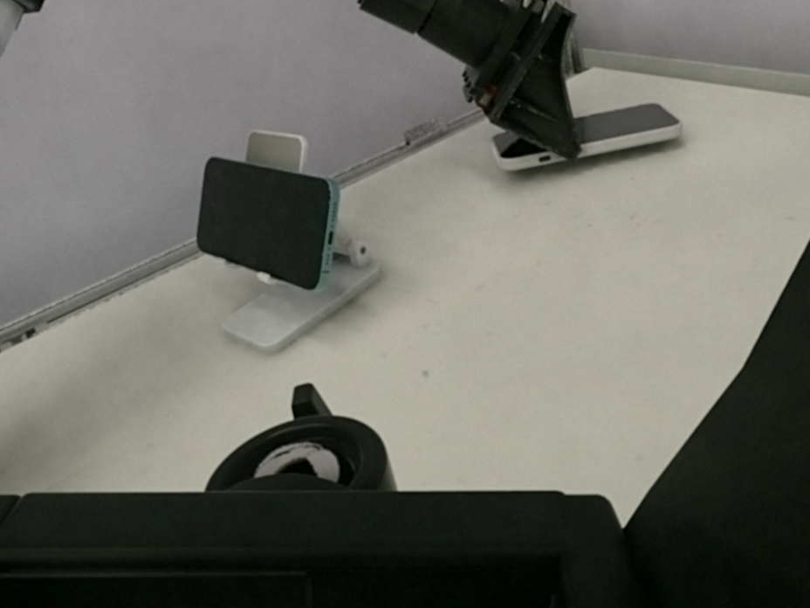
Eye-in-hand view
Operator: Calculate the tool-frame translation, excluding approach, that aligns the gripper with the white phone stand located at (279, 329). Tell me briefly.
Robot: Shift 2.5 inches to the left and 2.1 inches down.
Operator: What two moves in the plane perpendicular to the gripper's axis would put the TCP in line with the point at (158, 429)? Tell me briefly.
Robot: Move 5.1 inches to the left and 4.1 inches down.
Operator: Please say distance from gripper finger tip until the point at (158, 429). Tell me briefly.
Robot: Around 16.3 inches, I'd say.
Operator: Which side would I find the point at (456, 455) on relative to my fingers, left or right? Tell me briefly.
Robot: Right, I think.
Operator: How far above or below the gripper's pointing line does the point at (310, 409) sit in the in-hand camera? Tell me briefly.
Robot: 0.5 inches up in the tool frame.
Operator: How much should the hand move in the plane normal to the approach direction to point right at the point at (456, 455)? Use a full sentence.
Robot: Move the gripper 1.7 inches to the right and 3.6 inches down.
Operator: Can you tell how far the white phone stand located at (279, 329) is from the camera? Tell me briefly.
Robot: Roughly 21.1 inches from the viewpoint.
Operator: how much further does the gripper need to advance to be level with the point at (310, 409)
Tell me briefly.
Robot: Around 1.2 inches forward.
